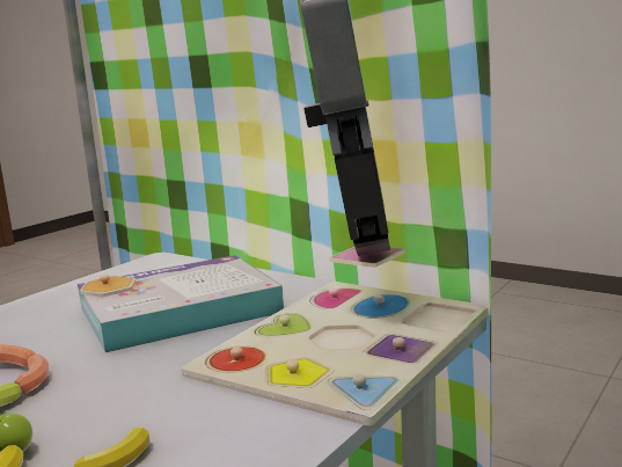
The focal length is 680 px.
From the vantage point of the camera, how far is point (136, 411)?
2.063 feet

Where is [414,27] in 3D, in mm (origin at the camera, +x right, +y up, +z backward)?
(122, 243, -799)

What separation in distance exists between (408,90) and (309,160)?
0.24m

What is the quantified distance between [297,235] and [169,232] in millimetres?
326

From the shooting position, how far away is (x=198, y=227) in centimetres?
124.8

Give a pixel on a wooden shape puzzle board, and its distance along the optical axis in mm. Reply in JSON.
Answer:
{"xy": [346, 348], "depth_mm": 727}

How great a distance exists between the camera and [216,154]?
1.18 meters

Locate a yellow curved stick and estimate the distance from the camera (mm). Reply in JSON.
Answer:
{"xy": [96, 464], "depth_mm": 524}

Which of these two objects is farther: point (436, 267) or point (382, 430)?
point (382, 430)

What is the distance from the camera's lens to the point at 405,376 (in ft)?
2.12

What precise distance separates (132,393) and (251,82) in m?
0.59

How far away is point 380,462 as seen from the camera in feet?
3.42

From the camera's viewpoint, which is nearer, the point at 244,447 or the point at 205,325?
the point at 244,447

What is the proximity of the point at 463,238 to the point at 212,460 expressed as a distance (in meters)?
0.42

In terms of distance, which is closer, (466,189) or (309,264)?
(466,189)

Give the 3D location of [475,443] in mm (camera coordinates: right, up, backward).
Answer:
(217, -276, -886)

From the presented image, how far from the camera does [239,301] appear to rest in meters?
0.82

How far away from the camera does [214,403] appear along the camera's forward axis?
63.5cm

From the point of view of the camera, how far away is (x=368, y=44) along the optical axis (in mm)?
865
